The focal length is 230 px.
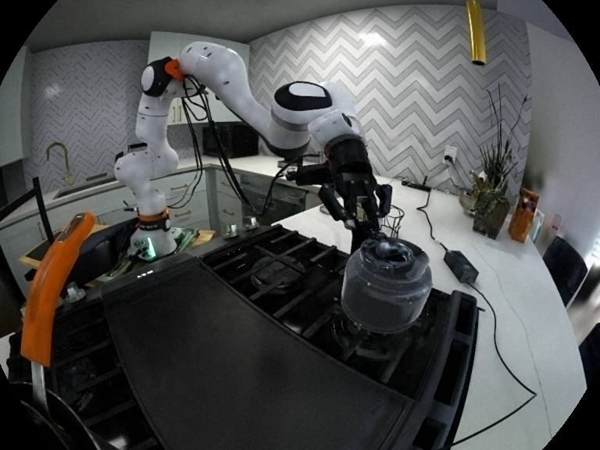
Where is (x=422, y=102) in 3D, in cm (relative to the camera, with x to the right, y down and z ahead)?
(79.0, -79.0, 117.8)

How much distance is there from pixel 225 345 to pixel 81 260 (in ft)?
2.265

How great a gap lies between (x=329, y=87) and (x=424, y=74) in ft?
3.981

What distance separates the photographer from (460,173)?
1163 millimetres

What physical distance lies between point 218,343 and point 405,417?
10.06 inches

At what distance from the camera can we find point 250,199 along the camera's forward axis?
5.291 ft

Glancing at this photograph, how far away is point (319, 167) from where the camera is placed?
447 mm

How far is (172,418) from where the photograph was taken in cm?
15.6

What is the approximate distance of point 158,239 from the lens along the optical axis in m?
0.728

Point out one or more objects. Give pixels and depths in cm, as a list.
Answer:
- griddle plate (189, 374): 21.6 cm
- glass teapot (380, 278): 25.2 cm
- orange carton (521, 224): 62.1 cm
- cast iron grate (346, 354): 26.0 cm
- potted plant (490, 213): 64.2 cm

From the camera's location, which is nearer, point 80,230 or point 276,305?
point 80,230

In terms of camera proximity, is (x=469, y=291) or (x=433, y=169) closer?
(x=469, y=291)

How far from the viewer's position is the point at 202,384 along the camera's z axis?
207 millimetres

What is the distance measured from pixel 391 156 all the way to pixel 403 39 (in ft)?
2.862

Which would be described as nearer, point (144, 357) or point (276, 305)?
point (144, 357)

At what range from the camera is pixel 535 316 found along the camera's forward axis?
0.957 feet

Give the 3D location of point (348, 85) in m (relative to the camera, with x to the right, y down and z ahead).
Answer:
(0.361, -1.049, 1.468)

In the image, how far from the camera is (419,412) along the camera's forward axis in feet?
0.557
